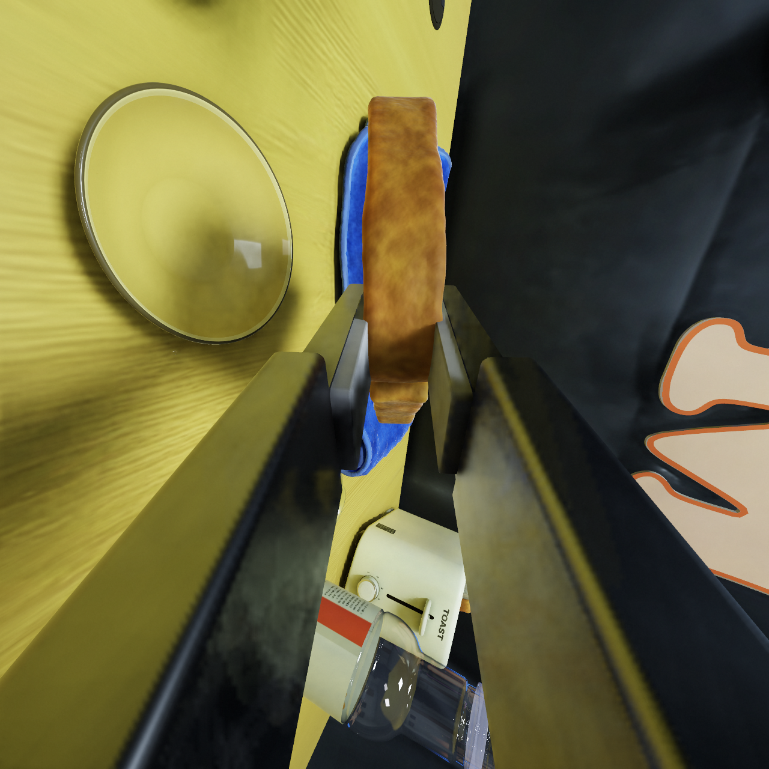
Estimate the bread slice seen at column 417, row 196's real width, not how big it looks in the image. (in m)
0.017 m
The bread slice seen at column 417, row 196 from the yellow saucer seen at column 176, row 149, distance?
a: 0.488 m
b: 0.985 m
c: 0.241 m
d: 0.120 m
d
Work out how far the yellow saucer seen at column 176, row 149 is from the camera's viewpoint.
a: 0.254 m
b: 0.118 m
b
